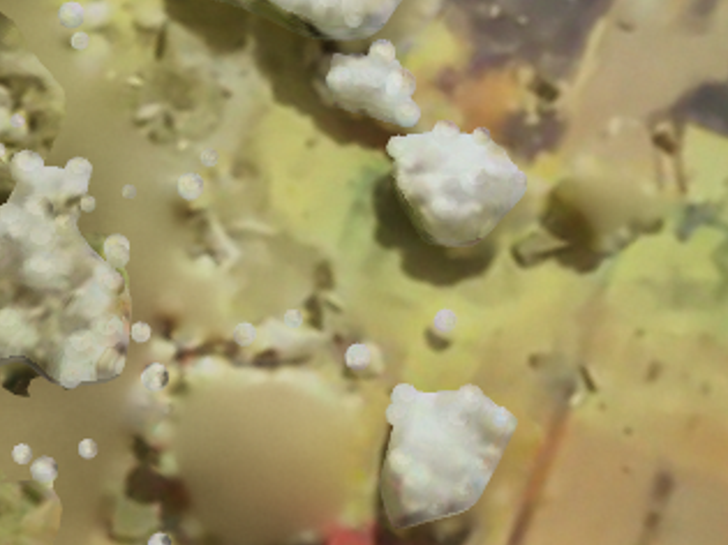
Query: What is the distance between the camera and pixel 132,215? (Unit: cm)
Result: About 37.6 cm from the camera.
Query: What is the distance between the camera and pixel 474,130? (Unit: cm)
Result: About 37.7 cm from the camera.
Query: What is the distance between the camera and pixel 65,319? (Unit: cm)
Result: About 35.4 cm from the camera.
